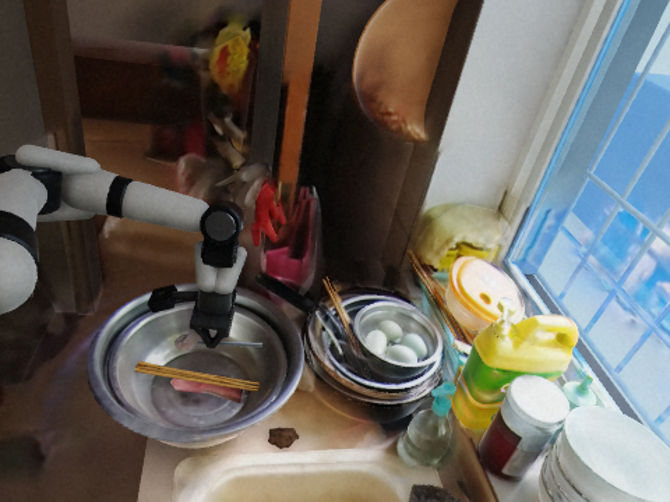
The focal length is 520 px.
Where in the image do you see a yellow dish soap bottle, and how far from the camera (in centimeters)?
(554, 350), 81.0 centimeters

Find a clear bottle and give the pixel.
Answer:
(429, 441)

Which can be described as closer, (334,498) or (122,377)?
(122,377)

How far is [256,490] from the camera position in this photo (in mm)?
885

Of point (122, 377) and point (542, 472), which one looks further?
point (122, 377)

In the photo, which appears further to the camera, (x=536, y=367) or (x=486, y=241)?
(x=486, y=241)

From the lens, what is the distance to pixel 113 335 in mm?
900

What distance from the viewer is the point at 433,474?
89.5 centimetres

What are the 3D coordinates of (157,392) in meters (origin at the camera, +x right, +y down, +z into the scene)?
(-0.319, 0.254, 0.918)

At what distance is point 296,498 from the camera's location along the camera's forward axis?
3.006 ft

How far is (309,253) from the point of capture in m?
1.22

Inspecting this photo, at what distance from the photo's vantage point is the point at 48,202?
739 mm

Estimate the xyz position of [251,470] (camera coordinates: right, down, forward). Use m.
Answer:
(-0.138, 0.365, 0.853)

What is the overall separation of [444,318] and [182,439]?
1.806ft

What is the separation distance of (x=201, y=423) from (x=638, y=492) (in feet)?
2.22

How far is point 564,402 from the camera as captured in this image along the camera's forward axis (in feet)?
2.55

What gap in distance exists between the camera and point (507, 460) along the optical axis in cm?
81.2

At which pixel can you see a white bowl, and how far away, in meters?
[605, 458], 0.791 meters

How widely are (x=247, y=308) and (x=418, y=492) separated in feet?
1.49

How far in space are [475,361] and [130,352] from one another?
0.60 meters
